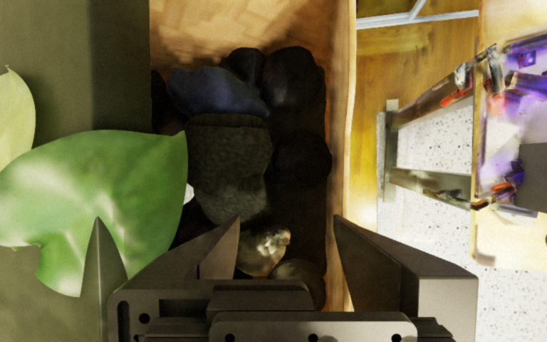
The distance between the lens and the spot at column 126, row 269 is 12 centimetres.
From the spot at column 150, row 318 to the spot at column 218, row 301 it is 2 centimetres.
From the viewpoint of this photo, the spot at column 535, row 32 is 45 centimetres away.
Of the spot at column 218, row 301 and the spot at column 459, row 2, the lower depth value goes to the spot at column 218, row 301.
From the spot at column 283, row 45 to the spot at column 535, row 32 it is 64 centimetres.
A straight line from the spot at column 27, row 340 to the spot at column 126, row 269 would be 8 centimetres long.
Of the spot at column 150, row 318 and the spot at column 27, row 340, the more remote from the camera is the spot at column 27, row 340.
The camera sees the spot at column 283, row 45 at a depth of 23 centimetres.
